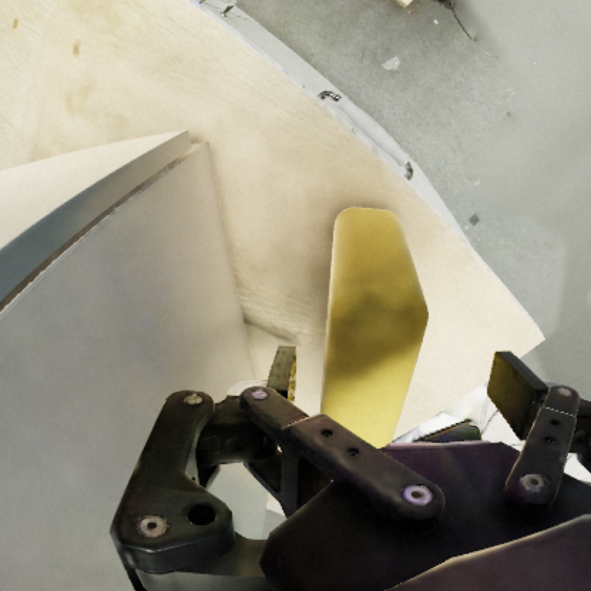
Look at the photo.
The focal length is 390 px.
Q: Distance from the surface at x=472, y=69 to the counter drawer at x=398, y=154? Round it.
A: 88 cm.
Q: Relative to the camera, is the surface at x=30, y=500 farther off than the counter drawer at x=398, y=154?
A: No.
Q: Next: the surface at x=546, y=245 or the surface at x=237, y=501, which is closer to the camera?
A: The surface at x=237, y=501.
